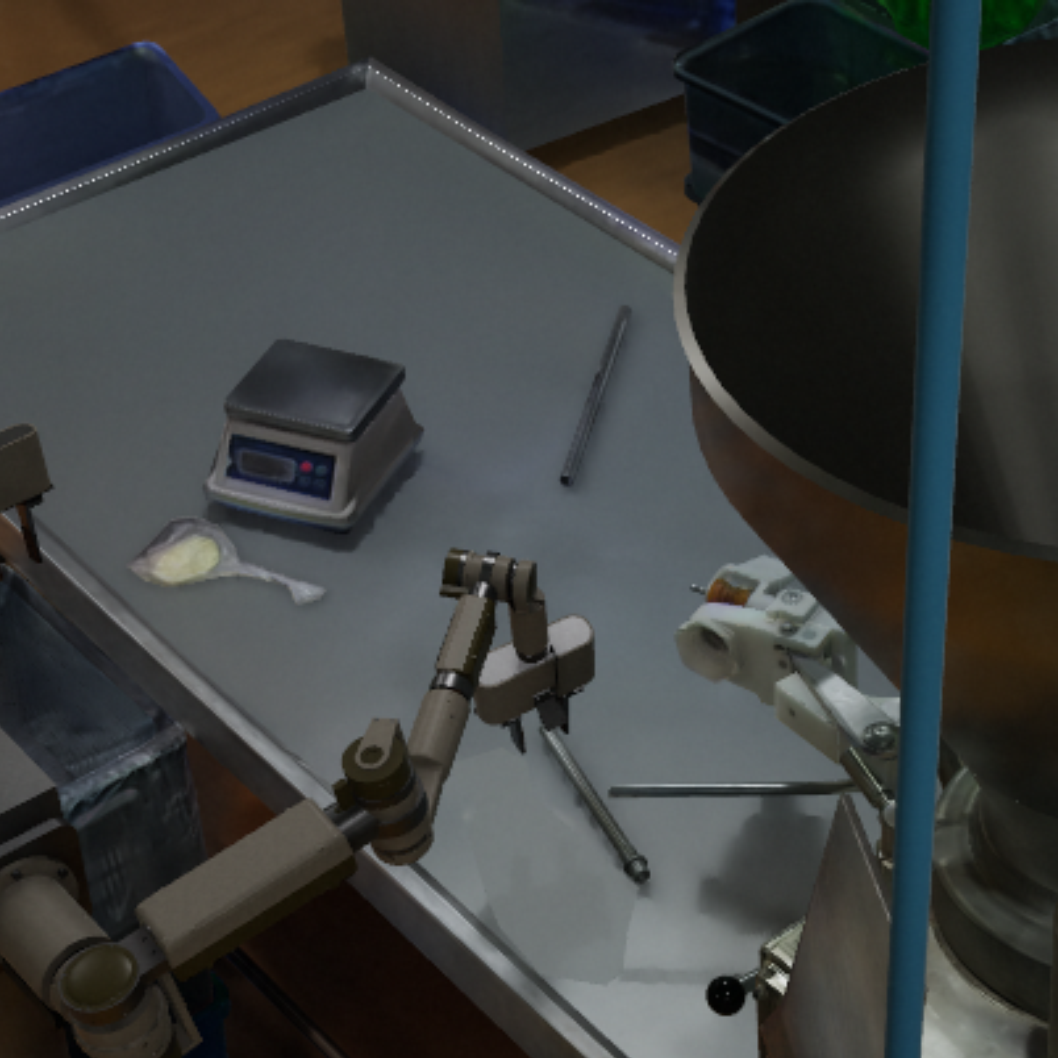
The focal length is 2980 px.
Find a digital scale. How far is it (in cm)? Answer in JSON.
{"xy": [303, 409], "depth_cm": 406.5}
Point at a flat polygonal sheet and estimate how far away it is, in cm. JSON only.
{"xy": [548, 864], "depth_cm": 357.6}
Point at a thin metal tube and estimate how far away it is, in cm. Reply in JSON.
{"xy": [622, 317], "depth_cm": 442.9}
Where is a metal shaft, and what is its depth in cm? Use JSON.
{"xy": [632, 864], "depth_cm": 353.8}
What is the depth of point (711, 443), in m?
2.411
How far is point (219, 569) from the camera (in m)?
4.029
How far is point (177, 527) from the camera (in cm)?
407.4
